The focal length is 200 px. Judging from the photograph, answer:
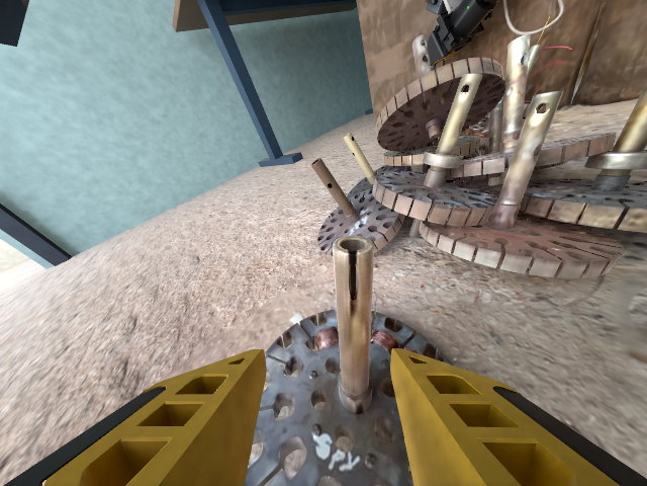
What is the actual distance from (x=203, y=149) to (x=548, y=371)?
1.559 m

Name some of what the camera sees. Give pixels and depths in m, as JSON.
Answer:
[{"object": "white flex", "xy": [507, 17], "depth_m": 0.403}, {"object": "rust red bare stator", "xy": [542, 239], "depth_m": 0.158}, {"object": "dark grey bare stator", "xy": [438, 193], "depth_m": 0.207}]

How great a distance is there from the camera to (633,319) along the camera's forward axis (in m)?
0.132

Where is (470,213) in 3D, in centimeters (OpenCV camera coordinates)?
(13.6, -2.8, 18.1)

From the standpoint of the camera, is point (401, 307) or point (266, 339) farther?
point (266, 339)

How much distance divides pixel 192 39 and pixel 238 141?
511mm

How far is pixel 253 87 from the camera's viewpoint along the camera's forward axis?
1.004 metres

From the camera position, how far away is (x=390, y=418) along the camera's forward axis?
0.108 metres

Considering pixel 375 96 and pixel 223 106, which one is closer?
pixel 375 96

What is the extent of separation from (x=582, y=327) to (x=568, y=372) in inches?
1.51

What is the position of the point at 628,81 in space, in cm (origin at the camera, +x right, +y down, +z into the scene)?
(58.5, -31.0, 37.6)

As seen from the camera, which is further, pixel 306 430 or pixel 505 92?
pixel 505 92

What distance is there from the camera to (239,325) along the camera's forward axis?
0.804ft

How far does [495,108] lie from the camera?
26.7 cm

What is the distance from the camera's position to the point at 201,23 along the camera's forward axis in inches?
39.82

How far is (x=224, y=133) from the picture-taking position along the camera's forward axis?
1.270 metres

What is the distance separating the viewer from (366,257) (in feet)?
0.227

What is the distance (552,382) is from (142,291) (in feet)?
1.977
